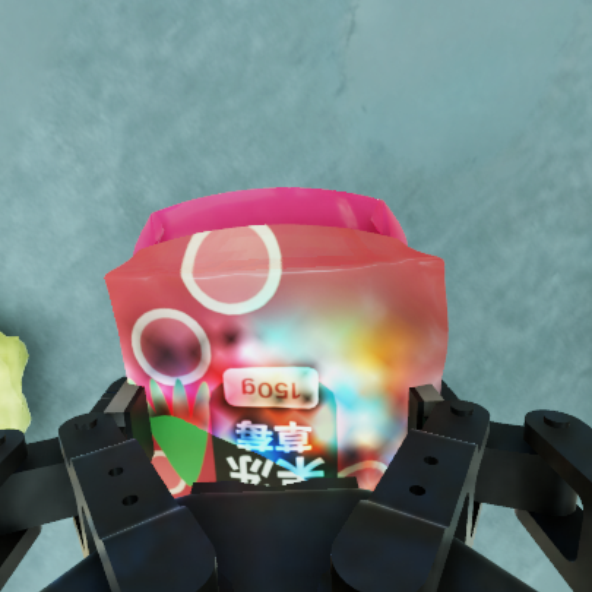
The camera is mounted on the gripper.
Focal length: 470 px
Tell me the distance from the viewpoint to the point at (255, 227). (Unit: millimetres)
Approx. 118 millimeters
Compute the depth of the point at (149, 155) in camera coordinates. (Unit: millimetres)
Approx. 208 millimeters
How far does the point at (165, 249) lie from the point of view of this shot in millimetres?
Approx. 118 millimeters
